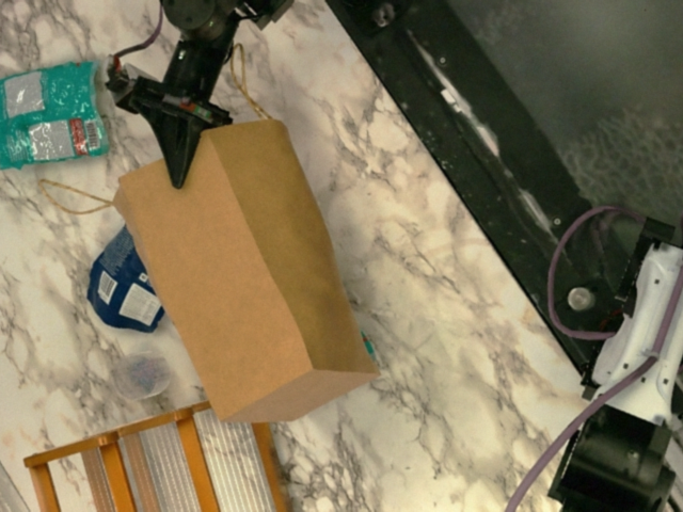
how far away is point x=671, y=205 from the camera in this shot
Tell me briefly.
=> Approximately 1.53 meters.
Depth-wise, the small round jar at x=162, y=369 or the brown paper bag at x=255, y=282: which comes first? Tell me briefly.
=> The brown paper bag is closest.
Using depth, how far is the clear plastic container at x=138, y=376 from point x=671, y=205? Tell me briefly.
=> Just about 0.69 meters.
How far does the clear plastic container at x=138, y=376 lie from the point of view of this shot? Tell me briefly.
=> It's 1.60 meters away.
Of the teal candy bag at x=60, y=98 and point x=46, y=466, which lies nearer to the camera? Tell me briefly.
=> Point x=46, y=466 is the nearer one.
